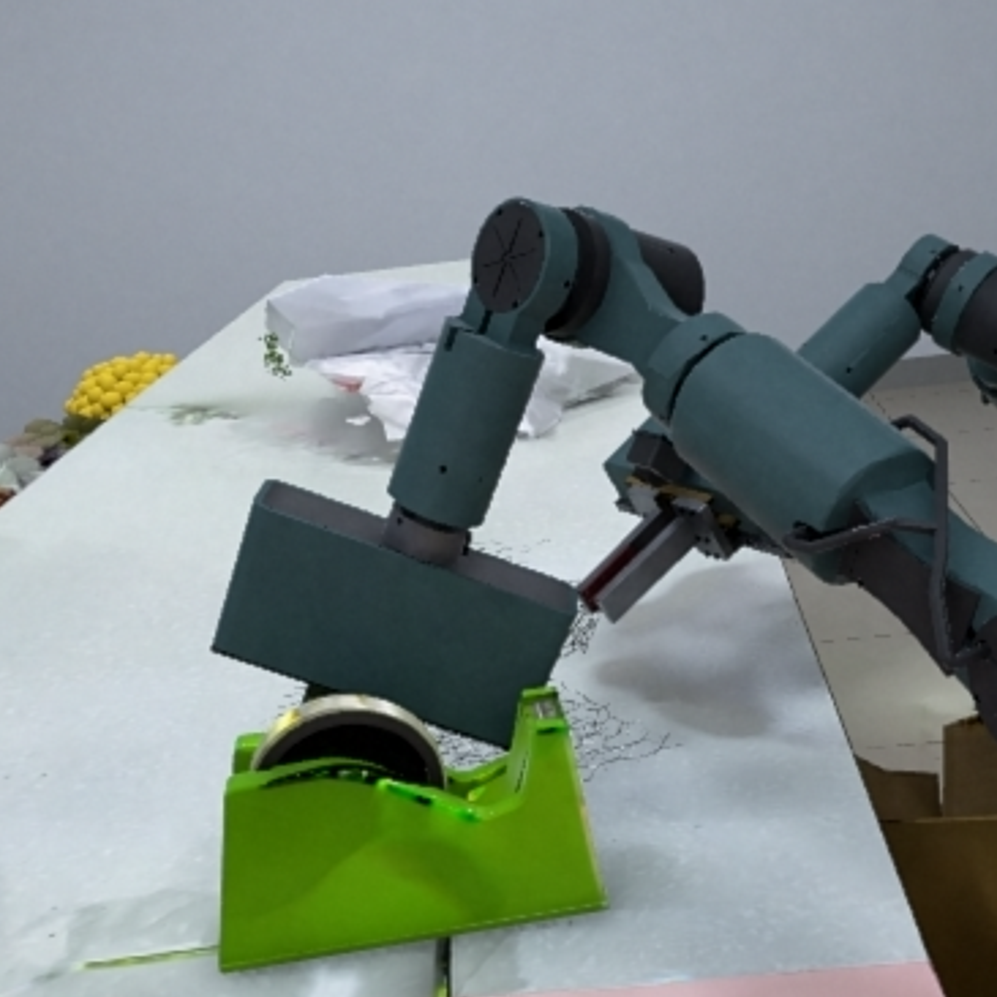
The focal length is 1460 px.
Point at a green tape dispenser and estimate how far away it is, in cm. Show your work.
Location: (358, 878)
Opposite edges: (220, 856), (582, 796)
Size in the image = sqrt((582 - 220)^2 + (856 - 796)^2) = 367 px
Actual size: about 15.2 cm
Distance = focal length * actual size / size in the image = 1460 * 15.2 / 367 = 60.5 cm
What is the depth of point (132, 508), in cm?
136.0
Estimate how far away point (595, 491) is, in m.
1.227
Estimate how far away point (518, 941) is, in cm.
61.8
